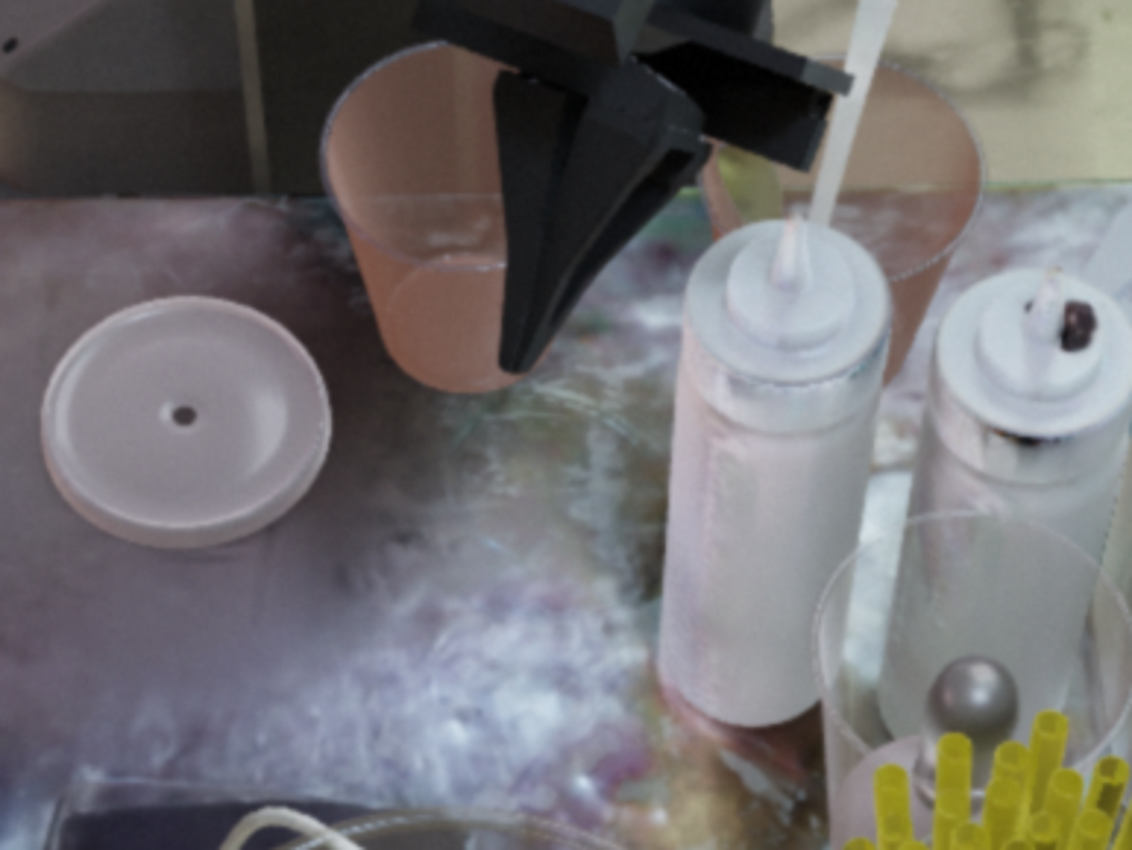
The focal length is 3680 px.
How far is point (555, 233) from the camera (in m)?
0.932
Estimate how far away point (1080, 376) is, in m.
1.024
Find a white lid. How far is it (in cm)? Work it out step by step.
Location: (127, 359)
Edge pixels: (41, 422), (331, 422)
Apparent size = 331 - 41 = 290 px
Actual size ≈ 9.9 cm
Distance from the camera = focal length · actual size / apparent size = 3680 · 9.9 / 290 = 125.6 cm
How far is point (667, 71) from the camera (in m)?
0.962
